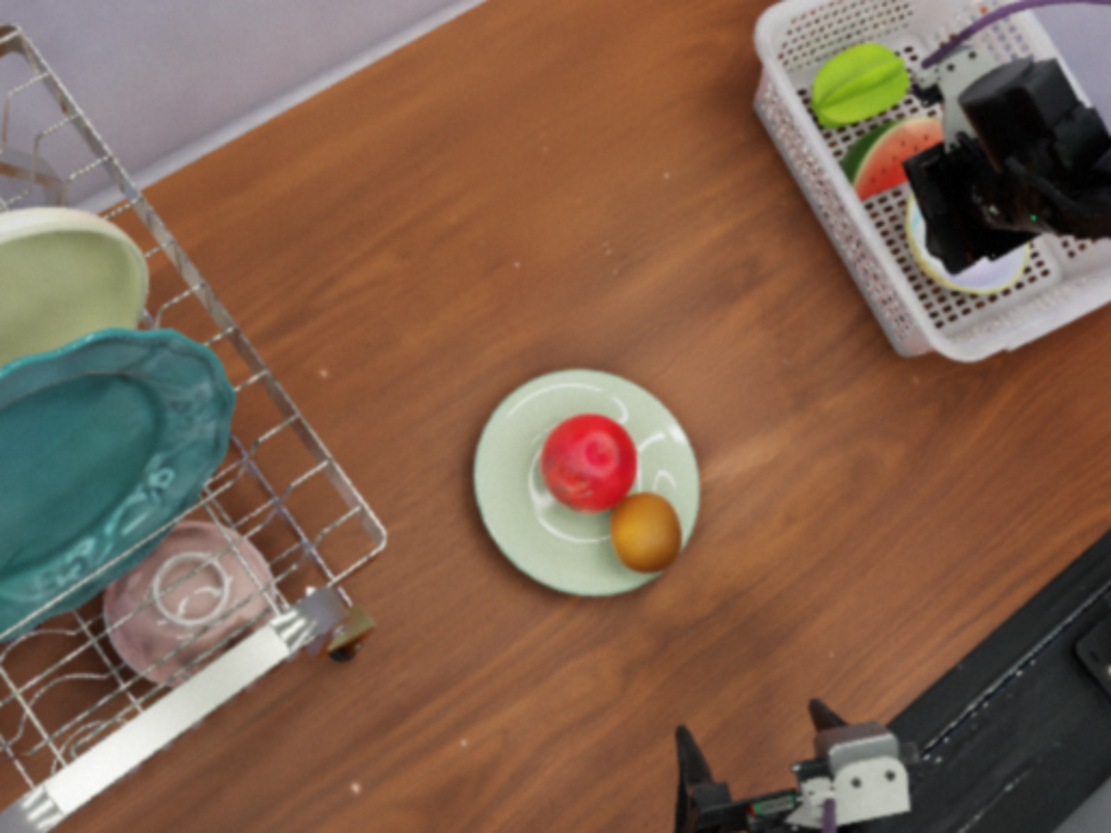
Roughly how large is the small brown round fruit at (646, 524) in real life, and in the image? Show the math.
True size ≈ 6.3 cm
Edge pixels: (646, 492), (646, 574)
Apparent size = 574 − 492 = 82 px
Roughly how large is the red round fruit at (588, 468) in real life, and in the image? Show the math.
True size ≈ 7.7 cm
Edge pixels: (588, 414), (588, 513)
Apparent size = 513 − 414 = 99 px
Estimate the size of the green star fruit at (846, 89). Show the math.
True size ≈ 9.4 cm
Edge pixels: (811, 107), (905, 60)
Apparent size = √((905 − 811)² + (107 − 60)²) = 105 px
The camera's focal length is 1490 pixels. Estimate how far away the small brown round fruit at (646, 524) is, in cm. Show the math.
Depth = focal length × true size ÷ apparent size = 1490 × 6.3 ÷ 82 = 114.5 cm
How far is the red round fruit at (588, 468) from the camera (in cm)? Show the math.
Depth = focal length × true size ÷ apparent size = 1490 × 7.7 ÷ 99 = 115.9 cm
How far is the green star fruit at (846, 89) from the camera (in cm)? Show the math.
Depth = focal length × true size ÷ apparent size = 1490 × 9.4 ÷ 105 = 133.4 cm
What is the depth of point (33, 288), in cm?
72.7
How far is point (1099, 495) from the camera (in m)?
1.311
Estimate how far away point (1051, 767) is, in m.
1.217
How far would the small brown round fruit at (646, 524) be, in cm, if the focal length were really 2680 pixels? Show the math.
Depth = focal length × true size ÷ apparent size = 2680 × 6.3 ÷ 82 = 205.9 cm
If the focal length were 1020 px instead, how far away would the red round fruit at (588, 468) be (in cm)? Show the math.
Depth = focal length × true size ÷ apparent size = 1020 × 7.7 ÷ 99 = 79.3 cm
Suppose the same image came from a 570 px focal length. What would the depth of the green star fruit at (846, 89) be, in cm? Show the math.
Depth = focal length × true size ÷ apparent size = 570 × 9.4 ÷ 105 = 51.0 cm
